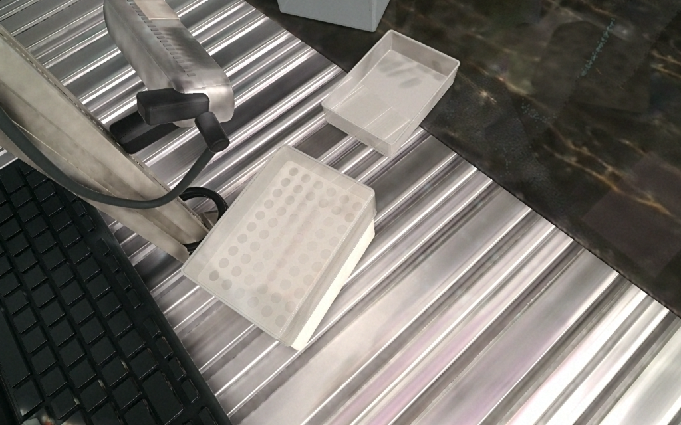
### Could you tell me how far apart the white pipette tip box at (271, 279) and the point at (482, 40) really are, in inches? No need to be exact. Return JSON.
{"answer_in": 13}

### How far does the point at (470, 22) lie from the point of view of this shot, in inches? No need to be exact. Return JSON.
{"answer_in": 17}

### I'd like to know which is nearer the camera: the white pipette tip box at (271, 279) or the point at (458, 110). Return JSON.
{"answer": "white pipette tip box at (271, 279)"}

